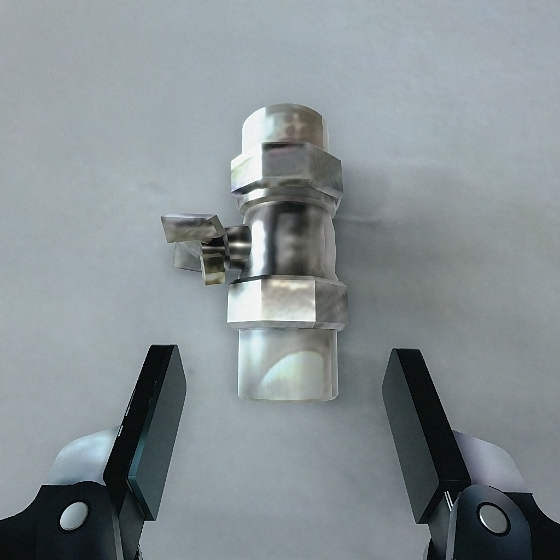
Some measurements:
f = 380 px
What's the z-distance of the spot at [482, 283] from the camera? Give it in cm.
about 15.0 centimeters
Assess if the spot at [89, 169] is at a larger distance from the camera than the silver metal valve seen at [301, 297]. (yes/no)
yes
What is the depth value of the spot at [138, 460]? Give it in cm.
about 7.7 centimeters
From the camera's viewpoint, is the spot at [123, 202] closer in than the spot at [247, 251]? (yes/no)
no
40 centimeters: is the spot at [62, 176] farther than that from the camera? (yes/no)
no
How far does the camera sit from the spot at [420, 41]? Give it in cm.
about 17.6 centimeters
